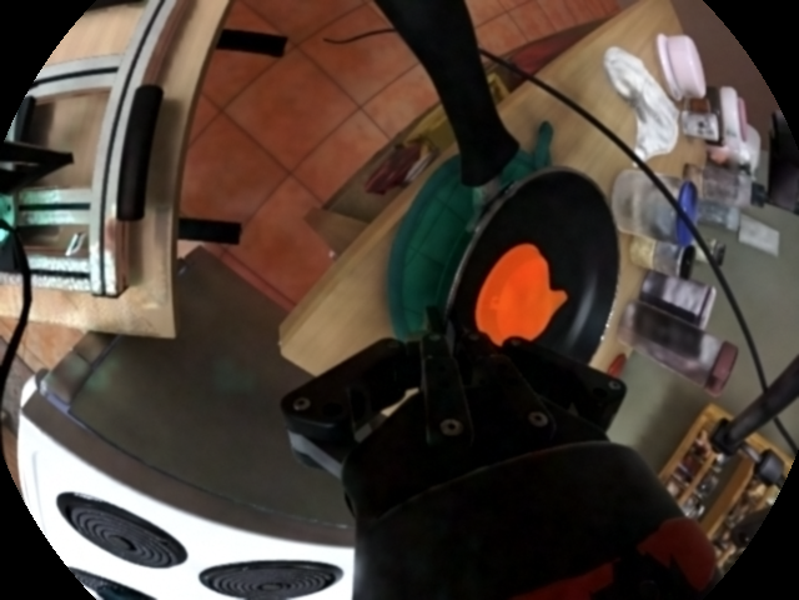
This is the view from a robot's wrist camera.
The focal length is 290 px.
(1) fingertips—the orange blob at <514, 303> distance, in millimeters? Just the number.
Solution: 67
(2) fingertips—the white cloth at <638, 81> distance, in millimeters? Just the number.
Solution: 379
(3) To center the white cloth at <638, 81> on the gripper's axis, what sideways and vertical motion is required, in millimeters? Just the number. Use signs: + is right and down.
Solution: (267, -246)
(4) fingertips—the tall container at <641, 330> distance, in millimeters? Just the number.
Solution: 377
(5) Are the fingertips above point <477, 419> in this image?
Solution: yes
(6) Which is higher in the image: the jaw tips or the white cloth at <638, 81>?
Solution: the white cloth at <638, 81>
